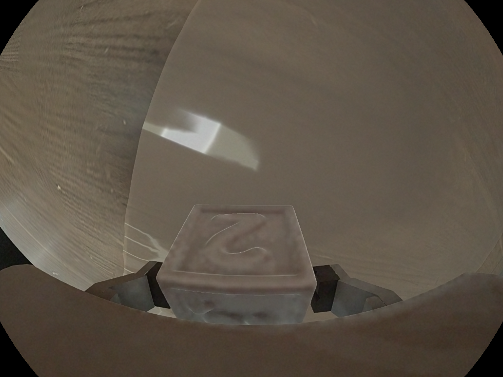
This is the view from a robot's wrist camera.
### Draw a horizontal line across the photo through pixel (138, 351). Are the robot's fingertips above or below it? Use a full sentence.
The robot's fingertips appear above pixel (138, 351) in the photo.

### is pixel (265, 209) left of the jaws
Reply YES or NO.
NO.

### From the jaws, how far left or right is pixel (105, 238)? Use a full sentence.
The TCP must translate sideways to align with pixel (105, 238), by 11.0 centimeters left.

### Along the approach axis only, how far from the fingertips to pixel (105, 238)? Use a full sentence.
The forward offset of pixel (105, 238) from the gripper's fingertips along the gripper's axis is 2.9 centimeters.

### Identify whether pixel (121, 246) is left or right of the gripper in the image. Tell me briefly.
Measured against the claw, pixel (121, 246) lies left.

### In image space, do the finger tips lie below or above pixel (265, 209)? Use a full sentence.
The finger tips appear below pixel (265, 209) in the frame.

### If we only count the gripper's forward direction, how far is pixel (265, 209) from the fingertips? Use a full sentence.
Along where the gripper points, the separation between its tips and pixel (265, 209) is 0.9 centimeters.

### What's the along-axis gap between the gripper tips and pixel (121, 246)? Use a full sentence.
The forward distance from the fingertips along the approach axis to pixel (121, 246) is 3.0 centimeters.

